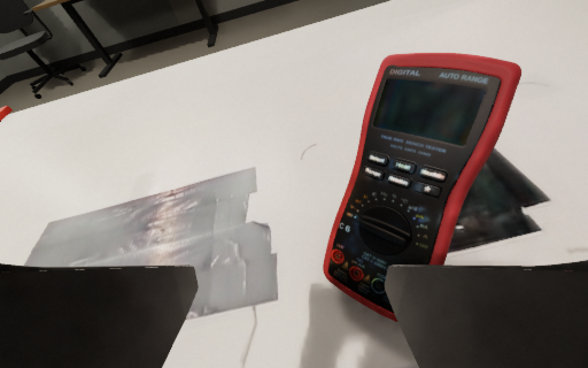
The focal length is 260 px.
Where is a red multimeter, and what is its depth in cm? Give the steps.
Pixel: (440, 146)
Endpoints: (368, 307), (456, 52)
Apparent size = sqrt((456 - 368)**2 + (307 - 52)**2) = 270 px
True size ~ 17.5 cm
Depth = focal length * true size / apparent size = 260 * 17.5 / 270 = 16.9 cm
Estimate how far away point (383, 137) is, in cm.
17.7
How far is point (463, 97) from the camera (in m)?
0.150
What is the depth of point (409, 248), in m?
0.174
